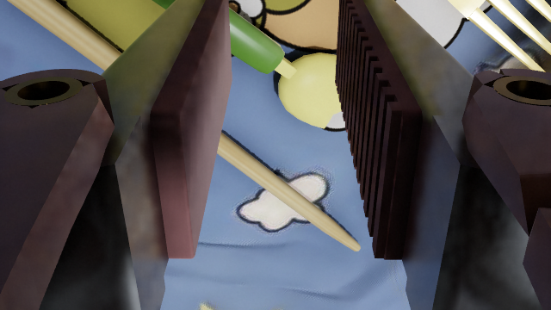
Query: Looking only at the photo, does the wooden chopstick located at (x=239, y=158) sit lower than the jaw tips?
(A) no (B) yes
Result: (B)
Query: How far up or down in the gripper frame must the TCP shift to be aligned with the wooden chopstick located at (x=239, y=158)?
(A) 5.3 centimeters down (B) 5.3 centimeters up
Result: (A)
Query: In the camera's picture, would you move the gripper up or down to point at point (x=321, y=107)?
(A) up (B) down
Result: (B)
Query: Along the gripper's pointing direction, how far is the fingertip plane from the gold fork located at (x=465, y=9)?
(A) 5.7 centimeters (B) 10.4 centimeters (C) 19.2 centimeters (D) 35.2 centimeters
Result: (A)
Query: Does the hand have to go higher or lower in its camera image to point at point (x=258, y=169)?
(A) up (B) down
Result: (B)
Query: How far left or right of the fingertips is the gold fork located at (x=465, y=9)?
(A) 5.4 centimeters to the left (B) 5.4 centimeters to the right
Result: (B)
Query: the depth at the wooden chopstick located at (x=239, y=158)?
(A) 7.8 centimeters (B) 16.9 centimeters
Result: (B)
